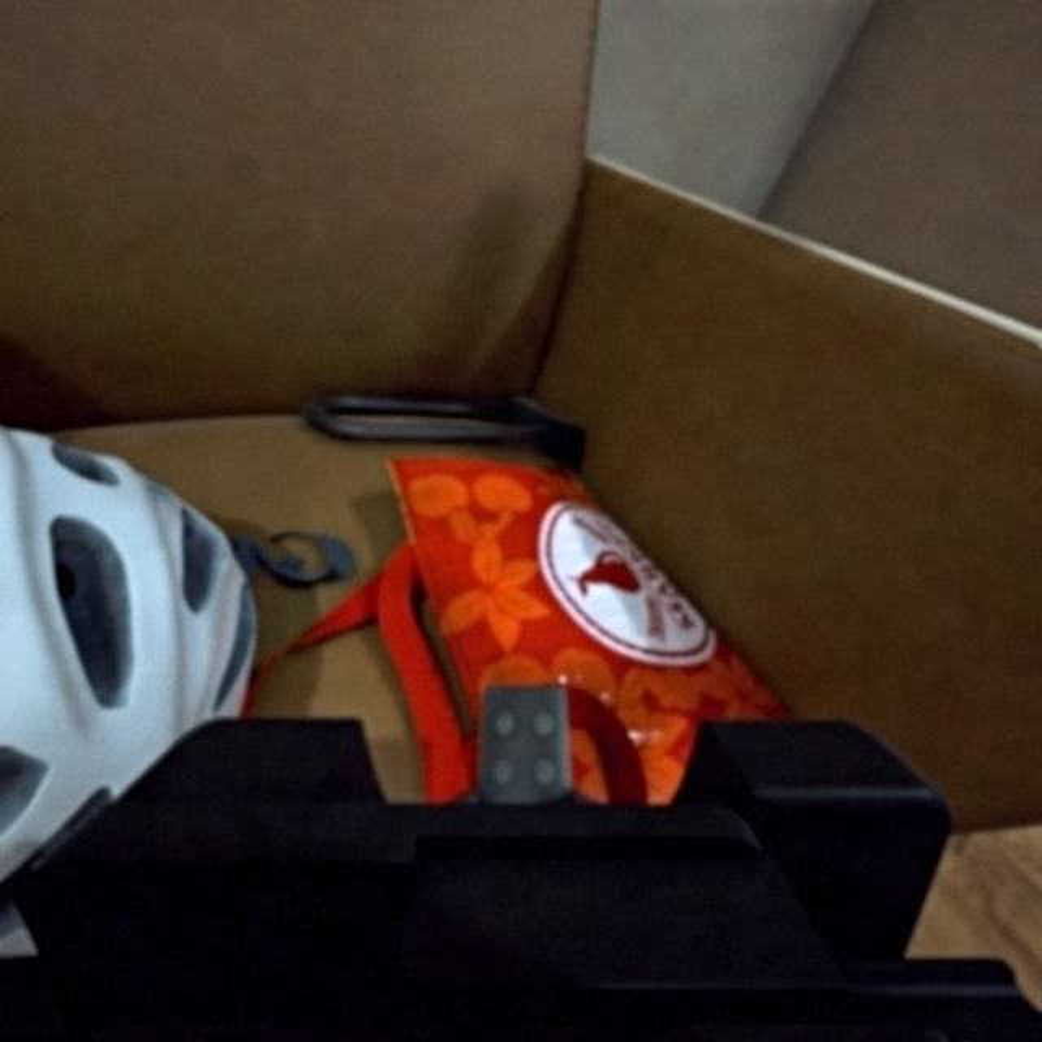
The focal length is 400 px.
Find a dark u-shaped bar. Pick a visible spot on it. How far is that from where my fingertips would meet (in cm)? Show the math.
Where the fingertips would meet: pixel (519, 798), depth ≈ 13.6 cm
Dark u-shaped bar: pixel (538, 420), depth ≈ 46.1 cm
Ahead = object depth − fingertip depth = 46.1 − 13.6 = 32.5 cm
Right of the fingertips ≈ 2.0 cm
Down from the fingertips ≈ -21.2 cm
Straight-line distance = √(ahead² + right² + down²) = √(32.5² + 2.0² + (-21.2)²) = 38.9 cm
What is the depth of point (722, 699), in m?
0.26
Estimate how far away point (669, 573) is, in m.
0.37
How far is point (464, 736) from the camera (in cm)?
21.5
